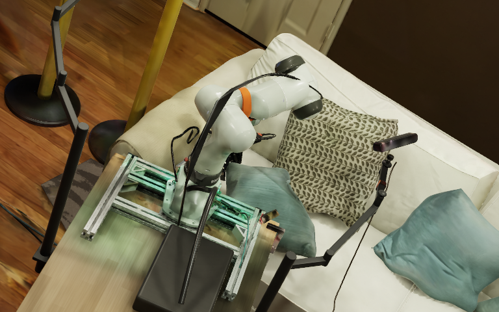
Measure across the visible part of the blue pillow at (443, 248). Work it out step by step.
True size ≈ 38.7 cm
Edge pixels: (411, 213), (482, 290)
Size in pixels = √((482 − 411)² + (290 − 213)²) = 105 px
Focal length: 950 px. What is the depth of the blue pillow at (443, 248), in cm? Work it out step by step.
Depth = focal length × true size ÷ size in pixels = 950 × 38.7 ÷ 105 = 350.1 cm
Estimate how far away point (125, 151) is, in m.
3.466
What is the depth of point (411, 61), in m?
5.065
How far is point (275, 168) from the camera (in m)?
3.598
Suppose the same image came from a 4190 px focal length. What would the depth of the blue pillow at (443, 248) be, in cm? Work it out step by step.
Depth = focal length × true size ÷ size in pixels = 4190 × 38.7 ÷ 105 = 1544.3 cm
